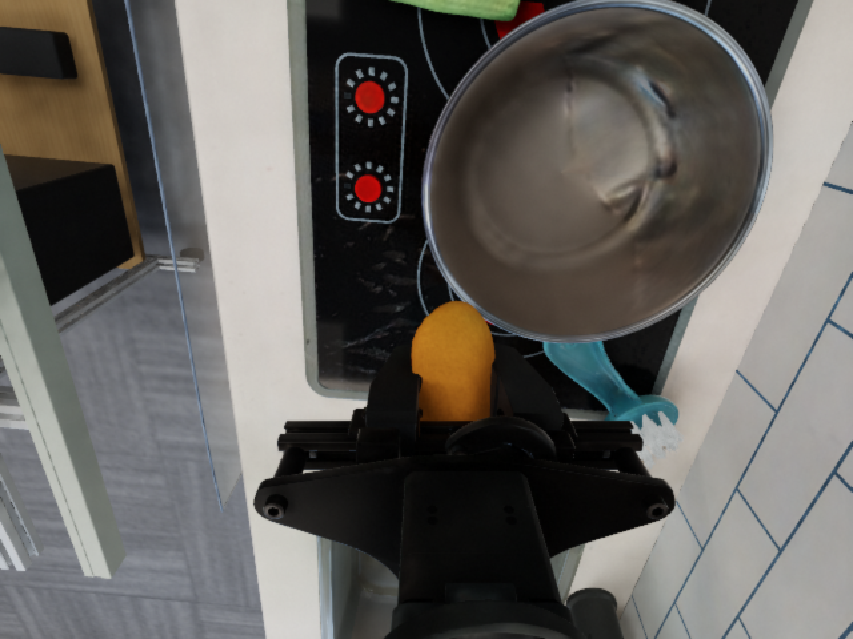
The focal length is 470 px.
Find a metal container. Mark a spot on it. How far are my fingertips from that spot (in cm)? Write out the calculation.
Where the fingertips would meet: at (452, 370), depth ~ 17.7 cm
Metal container: at (668, 179), depth ~ 20.0 cm
Forward = object depth - fingertip depth = 20.0 - 17.7 = 2.3 cm
Right of the fingertips ~ 9.3 cm
Down from the fingertips ~ -7.9 cm
Distance = sqrt(forward**2 + right**2 + down**2) = sqrt(2.3**2 + 9.3**2 + (-7.9)**2) = 12.4 cm
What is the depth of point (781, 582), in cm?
21.1
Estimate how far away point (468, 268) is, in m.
0.200
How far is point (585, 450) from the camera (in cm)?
13.0
